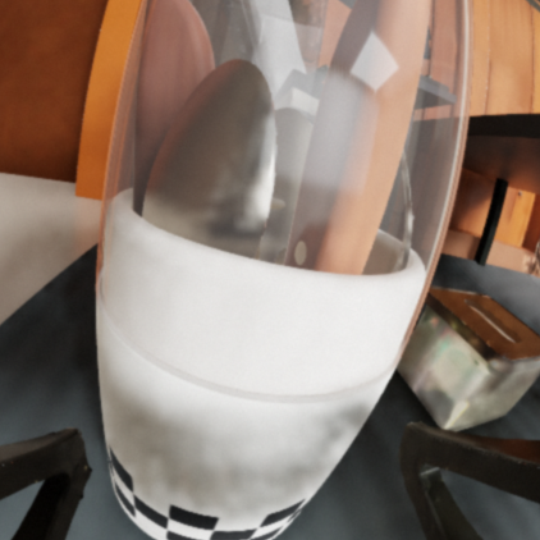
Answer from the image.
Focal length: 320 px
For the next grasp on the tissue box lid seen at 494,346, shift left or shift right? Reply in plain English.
From the hand's current position, the tissue box lid seen at 494,346 is to the right.
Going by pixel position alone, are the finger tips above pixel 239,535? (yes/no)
Yes.
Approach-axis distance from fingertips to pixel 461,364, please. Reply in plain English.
Along the tool axis, pixel 461,364 sits beyond the tool tip by 11.7 cm.
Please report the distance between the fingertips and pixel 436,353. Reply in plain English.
The straight-line distance between the gripper tips and pixel 436,353 is 22.9 cm.
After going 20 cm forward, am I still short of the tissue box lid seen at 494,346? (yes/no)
no
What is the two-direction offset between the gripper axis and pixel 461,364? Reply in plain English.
To center pixel 461,364 on the tool axis, the gripper moves 17.5 cm to the right and 4.2 cm down.
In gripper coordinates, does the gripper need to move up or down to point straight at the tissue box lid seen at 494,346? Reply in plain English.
In the tool frame, pointing straight at the tissue box lid seen at 494,346 requires the gripper to move down.
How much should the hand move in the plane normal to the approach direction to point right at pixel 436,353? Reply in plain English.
To line the gripper up with pixel 436,353 in its own frame, it should move 17.1 cm to the right and 4.3 cm down.
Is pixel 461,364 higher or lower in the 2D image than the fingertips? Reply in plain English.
In the 2D image, pixel 461,364 appears higher than the fingertips.
